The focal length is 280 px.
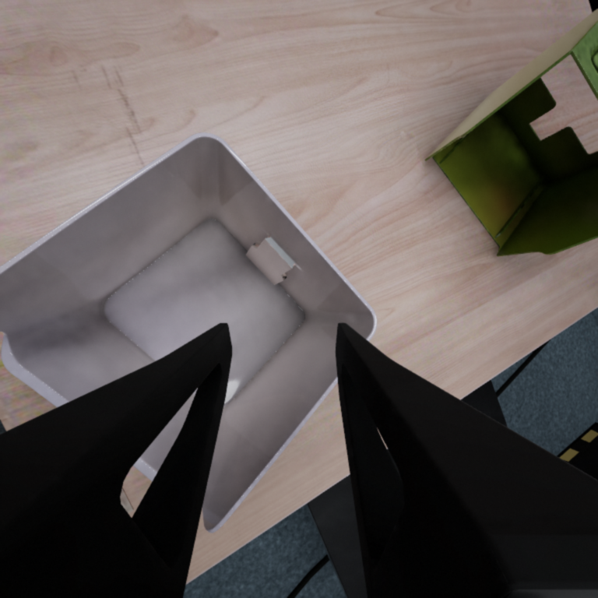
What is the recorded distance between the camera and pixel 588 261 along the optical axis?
1.231ft

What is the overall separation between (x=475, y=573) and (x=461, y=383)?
0.33m

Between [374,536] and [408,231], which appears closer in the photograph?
[374,536]

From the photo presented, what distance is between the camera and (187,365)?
0.213 ft

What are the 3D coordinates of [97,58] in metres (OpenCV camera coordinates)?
(-0.156, -0.187, 0.214)

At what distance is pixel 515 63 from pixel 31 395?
1.997ft

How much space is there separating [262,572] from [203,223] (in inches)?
42.30

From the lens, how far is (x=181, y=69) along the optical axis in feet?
0.76

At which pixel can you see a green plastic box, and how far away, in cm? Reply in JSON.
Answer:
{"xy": [556, 176], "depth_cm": 34.3}

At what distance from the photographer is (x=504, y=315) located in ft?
1.07

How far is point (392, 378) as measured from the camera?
0.06 m

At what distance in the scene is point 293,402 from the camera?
0.15m

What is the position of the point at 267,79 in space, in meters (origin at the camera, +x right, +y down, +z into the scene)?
(-0.029, -0.201, 0.253)

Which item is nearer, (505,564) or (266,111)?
(505,564)

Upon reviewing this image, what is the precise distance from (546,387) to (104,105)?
1.67 meters

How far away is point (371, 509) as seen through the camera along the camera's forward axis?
69mm

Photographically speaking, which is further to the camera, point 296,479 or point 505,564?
point 296,479

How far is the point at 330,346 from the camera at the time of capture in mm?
172
